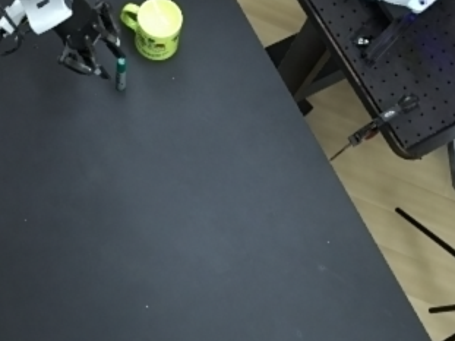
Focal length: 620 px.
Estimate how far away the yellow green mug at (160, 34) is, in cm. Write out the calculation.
Actual span: about 12.0 cm
Endpoints: (144, 3), (172, 55)
Apparent span = sqrt((172 - 144)^2 + (55 - 3)^2) = 59 px
Depth = focal length * actual span / apparent span = 620 * 12.0 / 59 = 126.1 cm
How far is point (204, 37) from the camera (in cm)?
127.8
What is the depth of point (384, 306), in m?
1.17
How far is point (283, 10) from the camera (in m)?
2.21
